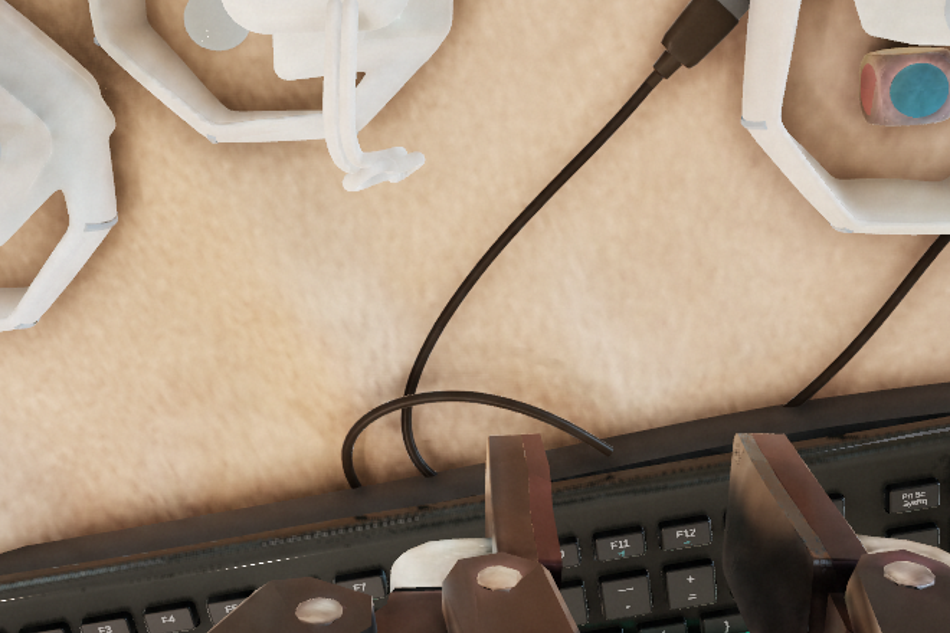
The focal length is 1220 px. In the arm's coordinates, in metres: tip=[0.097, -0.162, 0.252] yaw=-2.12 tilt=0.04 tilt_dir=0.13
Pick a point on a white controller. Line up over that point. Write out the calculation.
White controller: pixel (10, 99)
Where the gripper would land: (538, 224)
Gap right in the picture ≈ -0.129 m
Gap up in the picture ≈ 0.041 m
Picture right, in the arm's axes = (cos(yaw), sin(yaw)) = (cos(-2.12), sin(-2.12)) = (-0.522, -0.853)
Picture up, in the arm's axes = (-sin(yaw), cos(yaw)) = (0.853, -0.522)
Move = gap right · picture right + gap up · picture up = -0.129 · (-0.522, -0.853) + 0.041 · (0.853, -0.522) = (0.102, 0.089) m
Goal = tip + move = (0.097, -0.162) + (0.102, 0.089) = (0.199, -0.073) m
Distance to move = √(0.102² + 0.089²) = 0.135 m
Lined up before moving (within 0.02 m)? 0.135 ≥ 0.02, so no
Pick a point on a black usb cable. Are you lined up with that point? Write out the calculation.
Black usb cable: pixel (717, 23)
Where the gripper would land: (538, 224)
Gap right in the picture ≈ 0.045 m
Gap up in the picture ≈ 0.055 m
Picture right, in the arm's axes = (cos(yaw), sin(yaw)) = (cos(-2.12), sin(-2.12)) = (-0.522, -0.853)
Picture up, in the arm's axes = (-sin(yaw), cos(yaw)) = (0.853, -0.522)
Move = gap right · picture right + gap up · picture up = 0.045 · (-0.522, -0.853) + 0.055 · (0.853, -0.522) = (0.023, -0.067) m
Goal = tip + move = (0.097, -0.162) + (0.023, -0.067) = (0.120, -0.229) m
Distance to move = √(0.023² + (-0.067)²) = 0.071 m
Lined up (within 0.02 m)? 0.071 ≥ 0.02, so no
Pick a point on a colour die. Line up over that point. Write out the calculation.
Colour die: pixel (901, 85)
Where the gripper would land: (538, 224)
Gap right in the picture ≈ 0.092 m
Gap up in the picture ≈ 0.040 m
Picture right, in the arm's axes = (cos(yaw), sin(yaw)) = (cos(-2.12), sin(-2.12)) = (-0.522, -0.853)
Picture up, in the arm's axes = (-sin(yaw), cos(yaw)) = (0.853, -0.522)
Move = gap right · picture right + gap up · picture up = 0.092 · (-0.522, -0.853) + 0.040 · (0.853, -0.522) = (-0.014, -0.099) m
Goal = tip + move = (0.097, -0.162) + (-0.014, -0.099) = (0.083, -0.261) m
Distance to move = √((-0.014)² + (-0.099)²) = 0.100 m
Lined up before moving (within 0.02 m)? 0.100 ≥ 0.02, so no
